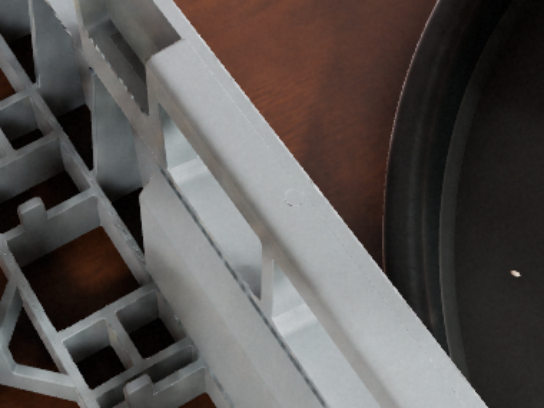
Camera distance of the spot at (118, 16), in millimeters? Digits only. 235
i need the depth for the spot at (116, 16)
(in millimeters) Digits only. 236
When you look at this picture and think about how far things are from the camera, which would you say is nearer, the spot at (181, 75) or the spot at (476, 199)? spot at (181, 75)
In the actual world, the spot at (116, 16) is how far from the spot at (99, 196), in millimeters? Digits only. 66
